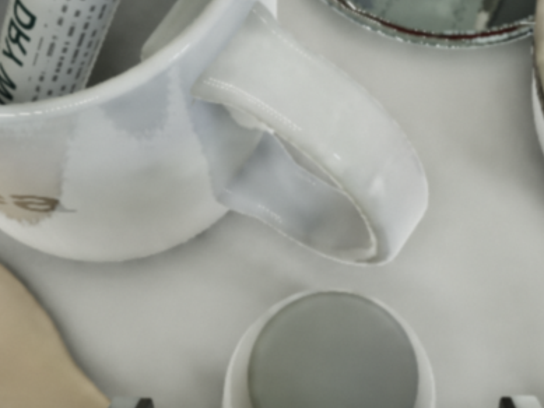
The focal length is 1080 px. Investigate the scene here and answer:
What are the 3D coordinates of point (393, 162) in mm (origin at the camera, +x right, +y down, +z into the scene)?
(20, -7, 180)

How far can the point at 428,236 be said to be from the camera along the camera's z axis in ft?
0.820

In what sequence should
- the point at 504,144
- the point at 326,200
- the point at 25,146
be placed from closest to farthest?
the point at 25,146 < the point at 326,200 < the point at 504,144

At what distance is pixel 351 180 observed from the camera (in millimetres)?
175

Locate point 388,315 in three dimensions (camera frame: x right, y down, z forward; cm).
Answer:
(1.9, 1.8, 17.4)

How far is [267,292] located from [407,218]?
6.2 centimetres

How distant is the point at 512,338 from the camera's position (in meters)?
0.243

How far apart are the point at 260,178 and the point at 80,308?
5.2 cm

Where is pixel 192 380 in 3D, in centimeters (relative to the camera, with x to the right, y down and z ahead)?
(-1.8, 4.0, 24.2)

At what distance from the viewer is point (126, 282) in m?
0.249

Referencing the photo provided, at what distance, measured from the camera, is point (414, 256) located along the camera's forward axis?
0.816 feet

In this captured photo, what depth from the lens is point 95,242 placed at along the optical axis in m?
0.229

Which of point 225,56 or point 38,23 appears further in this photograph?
point 38,23

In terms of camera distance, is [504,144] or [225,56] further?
[504,144]

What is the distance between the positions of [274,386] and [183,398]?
0.074m

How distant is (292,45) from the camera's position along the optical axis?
0.565ft

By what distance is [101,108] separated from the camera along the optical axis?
15.9 cm

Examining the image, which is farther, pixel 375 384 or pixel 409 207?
pixel 409 207

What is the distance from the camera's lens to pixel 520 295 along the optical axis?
0.245 metres

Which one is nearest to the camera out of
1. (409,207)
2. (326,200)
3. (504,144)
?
(409,207)

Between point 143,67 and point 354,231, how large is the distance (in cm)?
7.8

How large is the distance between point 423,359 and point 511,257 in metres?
0.074

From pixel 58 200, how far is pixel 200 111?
0.034m
